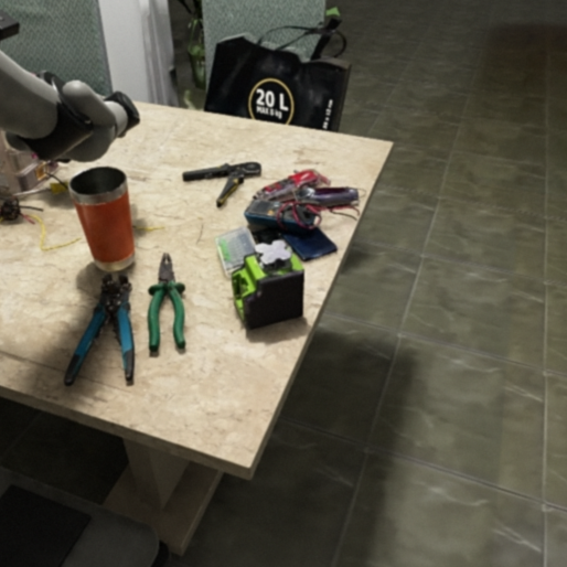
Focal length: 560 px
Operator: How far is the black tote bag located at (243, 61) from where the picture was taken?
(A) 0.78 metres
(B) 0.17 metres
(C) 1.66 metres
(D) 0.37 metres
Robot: C
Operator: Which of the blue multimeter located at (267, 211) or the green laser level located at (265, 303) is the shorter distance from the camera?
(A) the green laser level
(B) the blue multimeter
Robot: A
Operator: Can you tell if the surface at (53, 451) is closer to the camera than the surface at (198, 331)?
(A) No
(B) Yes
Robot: A
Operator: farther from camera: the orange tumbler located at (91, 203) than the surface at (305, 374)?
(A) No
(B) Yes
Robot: A
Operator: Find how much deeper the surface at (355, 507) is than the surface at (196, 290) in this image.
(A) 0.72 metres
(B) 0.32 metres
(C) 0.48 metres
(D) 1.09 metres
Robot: C
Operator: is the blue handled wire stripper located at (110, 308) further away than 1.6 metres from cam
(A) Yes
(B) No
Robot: B
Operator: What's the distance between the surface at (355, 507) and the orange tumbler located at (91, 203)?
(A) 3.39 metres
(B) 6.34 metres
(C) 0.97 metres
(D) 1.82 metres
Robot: C
